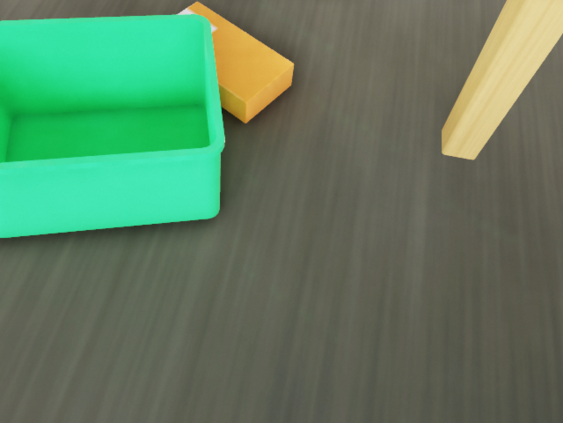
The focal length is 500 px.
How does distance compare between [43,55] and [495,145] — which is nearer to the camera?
[43,55]

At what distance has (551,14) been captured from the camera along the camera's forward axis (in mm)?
252

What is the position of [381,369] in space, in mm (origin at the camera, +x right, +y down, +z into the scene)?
(55, 87, 276)

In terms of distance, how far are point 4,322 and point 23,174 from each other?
3.42 inches

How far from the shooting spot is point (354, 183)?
33.8cm

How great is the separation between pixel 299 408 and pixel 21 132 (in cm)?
24.9

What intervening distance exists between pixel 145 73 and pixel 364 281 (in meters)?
0.192

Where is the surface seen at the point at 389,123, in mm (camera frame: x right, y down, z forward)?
(79, -64, 368)

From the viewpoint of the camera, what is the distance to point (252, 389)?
0.266 metres

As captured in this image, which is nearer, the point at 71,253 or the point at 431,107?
the point at 71,253

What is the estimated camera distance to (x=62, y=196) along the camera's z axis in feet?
0.871

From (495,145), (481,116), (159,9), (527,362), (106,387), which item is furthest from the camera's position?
(159,9)

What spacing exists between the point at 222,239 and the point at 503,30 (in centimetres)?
19.8

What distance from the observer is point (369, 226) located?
32.2cm

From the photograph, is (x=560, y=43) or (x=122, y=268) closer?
(x=122, y=268)

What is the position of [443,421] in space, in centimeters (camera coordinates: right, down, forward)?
(8.5, 11.0, 26.5)

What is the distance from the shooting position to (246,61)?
14.06 inches

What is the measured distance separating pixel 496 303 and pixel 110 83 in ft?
0.917

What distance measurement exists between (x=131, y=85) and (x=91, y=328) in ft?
0.520

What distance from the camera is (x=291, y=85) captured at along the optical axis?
379mm

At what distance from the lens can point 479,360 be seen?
28.3 centimetres

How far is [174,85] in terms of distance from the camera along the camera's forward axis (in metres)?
0.340

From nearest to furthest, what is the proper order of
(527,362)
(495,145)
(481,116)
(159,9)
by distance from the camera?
(527,362) → (481,116) → (495,145) → (159,9)
